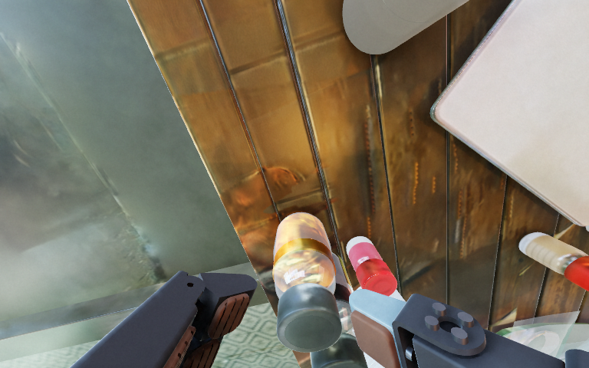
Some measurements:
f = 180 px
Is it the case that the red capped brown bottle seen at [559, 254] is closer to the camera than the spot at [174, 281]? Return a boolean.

false

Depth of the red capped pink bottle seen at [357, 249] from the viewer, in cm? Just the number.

16.0

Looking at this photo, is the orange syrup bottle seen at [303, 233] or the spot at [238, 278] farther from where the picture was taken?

orange syrup bottle seen at [303, 233]

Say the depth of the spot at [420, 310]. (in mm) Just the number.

67

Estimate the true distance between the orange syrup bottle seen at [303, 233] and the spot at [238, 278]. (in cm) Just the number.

5.5

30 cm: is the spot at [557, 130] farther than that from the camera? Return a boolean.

false

